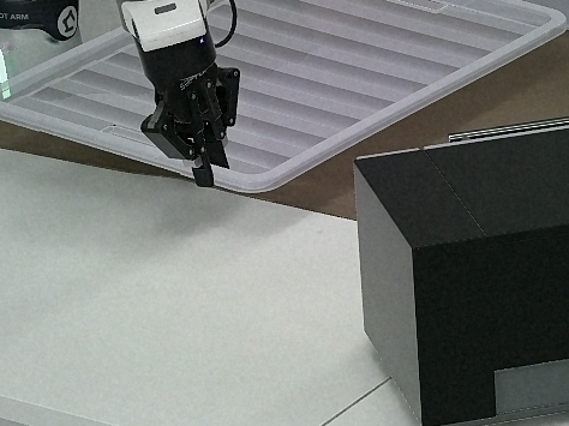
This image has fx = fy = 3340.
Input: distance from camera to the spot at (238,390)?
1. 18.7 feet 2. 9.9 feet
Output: 2
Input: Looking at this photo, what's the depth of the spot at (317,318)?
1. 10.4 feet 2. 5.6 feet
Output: 1
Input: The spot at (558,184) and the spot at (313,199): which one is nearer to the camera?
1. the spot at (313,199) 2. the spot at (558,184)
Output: 2
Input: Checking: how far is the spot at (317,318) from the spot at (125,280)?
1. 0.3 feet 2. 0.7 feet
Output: 2
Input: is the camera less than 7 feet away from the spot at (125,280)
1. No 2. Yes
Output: 1
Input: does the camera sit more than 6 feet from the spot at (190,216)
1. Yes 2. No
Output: 1
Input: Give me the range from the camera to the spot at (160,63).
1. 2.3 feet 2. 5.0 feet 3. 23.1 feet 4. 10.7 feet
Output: 4
